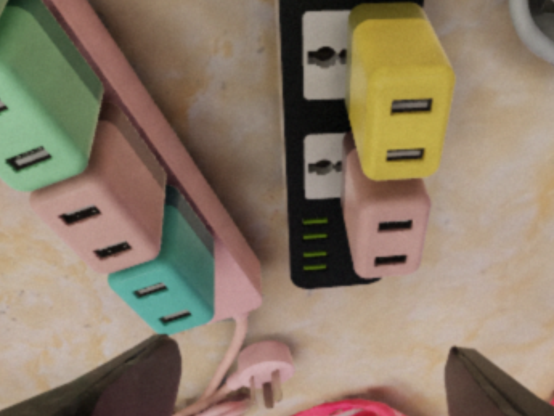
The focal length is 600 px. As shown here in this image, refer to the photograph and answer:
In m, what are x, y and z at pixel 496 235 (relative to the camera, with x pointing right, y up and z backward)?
(0.127, -0.016, -0.333)

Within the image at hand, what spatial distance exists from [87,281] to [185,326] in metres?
0.111

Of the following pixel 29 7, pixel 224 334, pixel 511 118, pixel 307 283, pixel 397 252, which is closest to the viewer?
pixel 29 7

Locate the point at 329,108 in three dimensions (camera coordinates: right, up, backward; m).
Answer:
(0.021, 0.037, -0.234)

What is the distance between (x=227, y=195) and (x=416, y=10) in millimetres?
137

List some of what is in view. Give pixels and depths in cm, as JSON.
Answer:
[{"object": "pink power strip", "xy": [236, 296], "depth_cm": 30.9}, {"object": "yellow plug", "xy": [408, 68], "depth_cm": 17.4}, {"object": "green plug", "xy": [39, 101], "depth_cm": 18.0}, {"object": "black power strip", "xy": [307, 63], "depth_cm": 22.2}]

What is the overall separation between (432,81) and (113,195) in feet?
0.347

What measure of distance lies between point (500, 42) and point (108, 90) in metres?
0.158

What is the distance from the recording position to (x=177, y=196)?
9.97 inches

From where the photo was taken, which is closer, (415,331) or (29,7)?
(29,7)

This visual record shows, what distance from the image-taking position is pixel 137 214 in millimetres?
212

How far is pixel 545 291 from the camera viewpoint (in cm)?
37.2

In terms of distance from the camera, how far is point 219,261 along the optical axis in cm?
29.1

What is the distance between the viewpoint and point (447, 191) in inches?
12.15

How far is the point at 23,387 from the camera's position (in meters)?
0.400

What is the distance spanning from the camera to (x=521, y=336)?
405 millimetres

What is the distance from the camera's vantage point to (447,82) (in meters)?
0.175
